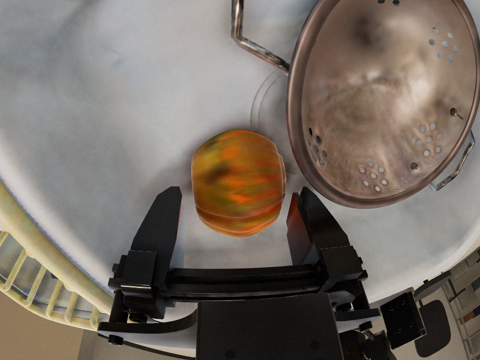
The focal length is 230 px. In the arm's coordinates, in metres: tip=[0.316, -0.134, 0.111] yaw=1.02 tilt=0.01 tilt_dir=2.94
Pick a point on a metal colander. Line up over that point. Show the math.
Metal colander: at (347, 73)
Spot straight below the gripper: (234, 182)
Gap right in the picture ≈ 0.046 m
Gap up in the picture ≈ 0.067 m
Picture right, in the arm's axes = (cos(yaw), sin(yaw)) = (cos(1.02), sin(1.02)) = (0.523, 0.852)
Picture up, in the arm's axes = (-sin(yaw), cos(yaw)) = (-0.852, 0.523)
Move = gap right · picture right + gap up · picture up = 0.046 · (0.523, 0.852) + 0.067 · (-0.852, 0.523) = (-0.033, 0.074) m
Target = tip + move = (0.316, -0.134) + (-0.033, 0.074) = (0.283, -0.060) m
Distance to move = √((-0.033)² + 0.074²) = 0.081 m
Already lined up (within 0.02 m)? 0.081 ≥ 0.02, so no
